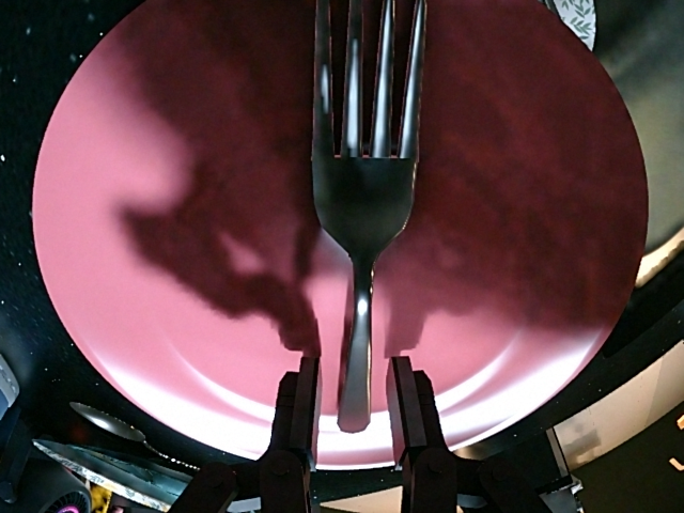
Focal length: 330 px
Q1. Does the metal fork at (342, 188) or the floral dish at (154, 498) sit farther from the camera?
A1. the floral dish

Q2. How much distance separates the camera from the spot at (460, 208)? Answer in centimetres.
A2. ~9.0 centimetres

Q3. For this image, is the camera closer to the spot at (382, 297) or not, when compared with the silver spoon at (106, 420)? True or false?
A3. true

